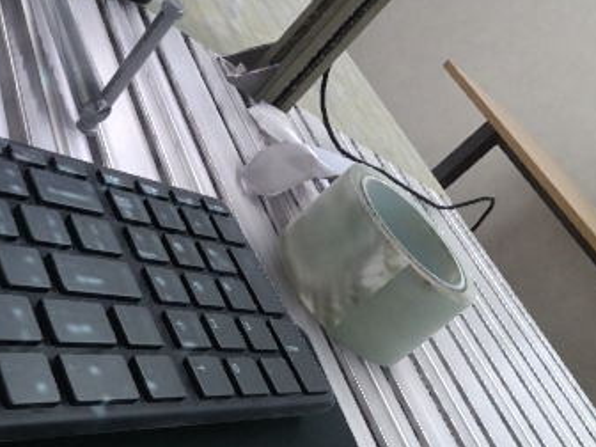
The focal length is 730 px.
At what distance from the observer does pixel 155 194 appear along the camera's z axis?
290mm

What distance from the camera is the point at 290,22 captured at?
83.4 centimetres

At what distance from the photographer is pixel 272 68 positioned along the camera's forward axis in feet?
1.737

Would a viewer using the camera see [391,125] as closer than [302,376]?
No

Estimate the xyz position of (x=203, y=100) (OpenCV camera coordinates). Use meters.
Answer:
(-0.060, -0.078, 0.463)

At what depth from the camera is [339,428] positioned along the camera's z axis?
309 millimetres

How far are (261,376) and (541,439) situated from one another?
0.305 metres

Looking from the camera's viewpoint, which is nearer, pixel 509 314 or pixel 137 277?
pixel 137 277

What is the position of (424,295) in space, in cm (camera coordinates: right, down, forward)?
(6.1, 3.5, 35.3)

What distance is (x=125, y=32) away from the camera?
1.461ft

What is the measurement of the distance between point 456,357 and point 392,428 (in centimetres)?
13.8

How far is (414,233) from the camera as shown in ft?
1.408

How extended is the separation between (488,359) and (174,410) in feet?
1.181

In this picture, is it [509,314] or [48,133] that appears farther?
[509,314]

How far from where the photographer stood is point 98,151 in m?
0.342

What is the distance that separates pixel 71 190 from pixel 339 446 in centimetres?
14.8

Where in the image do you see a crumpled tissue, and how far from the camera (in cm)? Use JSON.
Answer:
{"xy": [274, 162], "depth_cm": 42.5}

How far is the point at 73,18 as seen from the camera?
0.347 meters
